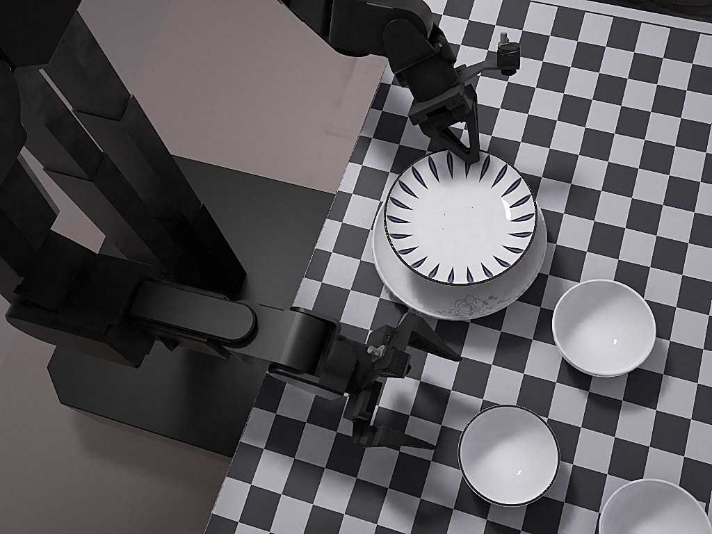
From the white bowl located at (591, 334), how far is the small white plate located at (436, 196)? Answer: 25.2cm
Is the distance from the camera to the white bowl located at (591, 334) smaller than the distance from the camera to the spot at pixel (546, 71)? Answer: Yes
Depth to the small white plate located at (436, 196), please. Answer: 100.5cm
